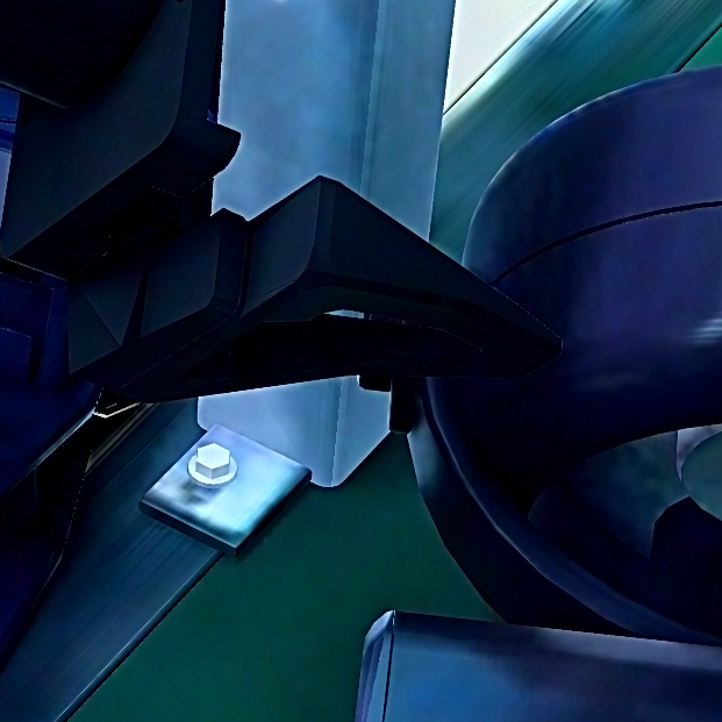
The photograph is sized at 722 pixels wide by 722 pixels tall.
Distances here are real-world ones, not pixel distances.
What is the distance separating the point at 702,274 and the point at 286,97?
13.1 centimetres

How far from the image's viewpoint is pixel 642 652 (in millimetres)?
814

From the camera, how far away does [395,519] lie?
3.250ft

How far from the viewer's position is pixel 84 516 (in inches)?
38.69

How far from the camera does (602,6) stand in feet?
3.746

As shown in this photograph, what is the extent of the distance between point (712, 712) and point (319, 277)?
0.120 m

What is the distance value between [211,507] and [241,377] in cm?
19.3

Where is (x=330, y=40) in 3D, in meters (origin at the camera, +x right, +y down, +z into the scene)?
(-0.006, -0.069, 0.912)

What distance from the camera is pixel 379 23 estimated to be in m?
0.904

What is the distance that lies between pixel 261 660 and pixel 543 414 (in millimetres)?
128

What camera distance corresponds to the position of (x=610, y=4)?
1.143 m

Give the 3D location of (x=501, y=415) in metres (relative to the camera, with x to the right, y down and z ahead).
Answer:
(0.028, 0.011, 0.863)

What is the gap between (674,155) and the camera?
85.4cm

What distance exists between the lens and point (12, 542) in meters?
0.971

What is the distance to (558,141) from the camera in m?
0.878

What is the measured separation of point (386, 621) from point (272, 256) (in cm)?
9.4

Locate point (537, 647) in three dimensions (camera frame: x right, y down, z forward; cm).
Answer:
(3.4, 5.4, 81.1)
